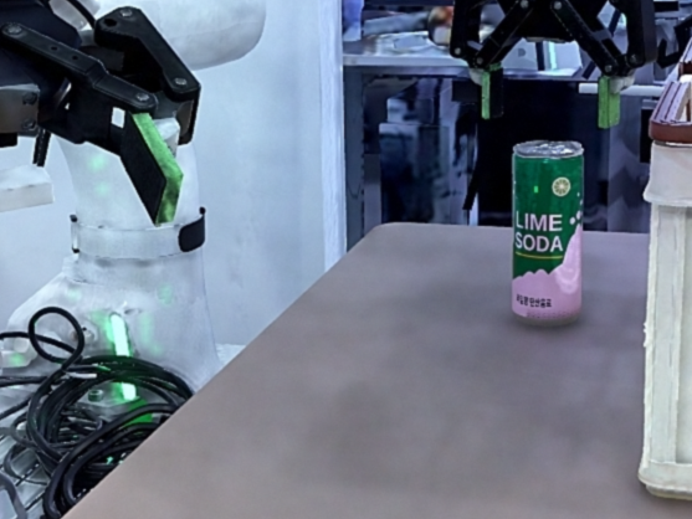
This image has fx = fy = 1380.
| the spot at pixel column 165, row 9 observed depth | 44.8 inches |
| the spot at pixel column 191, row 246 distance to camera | 47.2 inches |
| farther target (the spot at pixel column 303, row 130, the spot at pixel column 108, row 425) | The spot at pixel column 303, row 130 |
